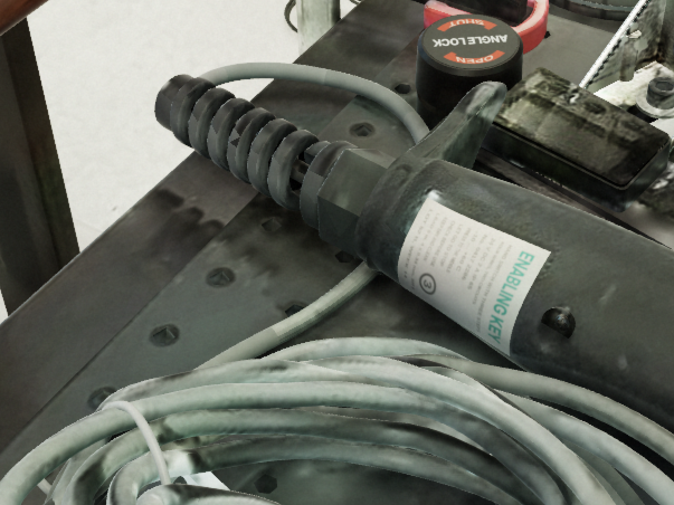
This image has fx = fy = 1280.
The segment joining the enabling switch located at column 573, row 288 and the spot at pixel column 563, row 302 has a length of 4 millimetres.
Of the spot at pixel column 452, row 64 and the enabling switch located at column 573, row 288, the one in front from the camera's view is the enabling switch located at column 573, row 288.
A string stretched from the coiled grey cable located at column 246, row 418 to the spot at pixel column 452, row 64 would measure 151 millimetres.
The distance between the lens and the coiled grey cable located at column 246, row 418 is 272 millimetres.
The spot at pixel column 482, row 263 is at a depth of 313 millimetres.
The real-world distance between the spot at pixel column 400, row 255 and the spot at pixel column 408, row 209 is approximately 12 millimetres.
